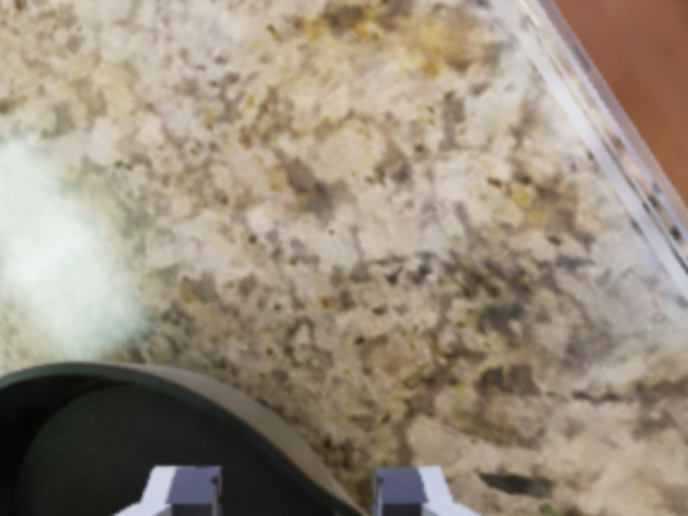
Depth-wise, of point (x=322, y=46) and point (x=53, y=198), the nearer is point (x=322, y=46).
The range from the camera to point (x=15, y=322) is 250 mm.
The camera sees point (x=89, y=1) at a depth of 212 mm.
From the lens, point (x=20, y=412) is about 240 mm away.
